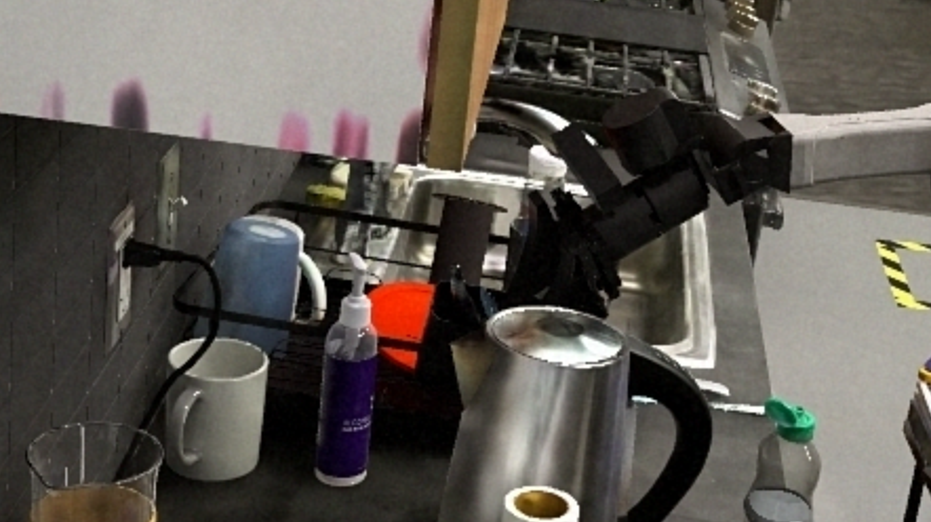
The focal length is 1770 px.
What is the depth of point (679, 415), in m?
1.48
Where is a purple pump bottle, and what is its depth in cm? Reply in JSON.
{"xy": [344, 388], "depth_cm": 158.4}
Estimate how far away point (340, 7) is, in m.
0.92
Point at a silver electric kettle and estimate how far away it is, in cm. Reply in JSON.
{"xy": [544, 390], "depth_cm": 138.7}
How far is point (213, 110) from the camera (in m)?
0.94
